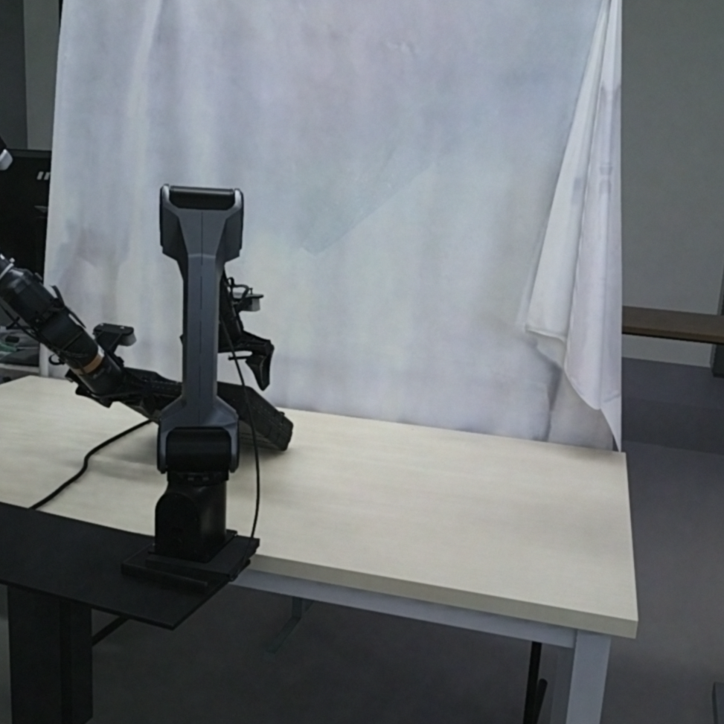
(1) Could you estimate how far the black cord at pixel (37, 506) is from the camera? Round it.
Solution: 1.2m, roughly.
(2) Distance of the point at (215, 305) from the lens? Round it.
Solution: About 0.9m from the camera.
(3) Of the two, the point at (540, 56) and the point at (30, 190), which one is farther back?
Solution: The point at (30, 190) is the farther one.
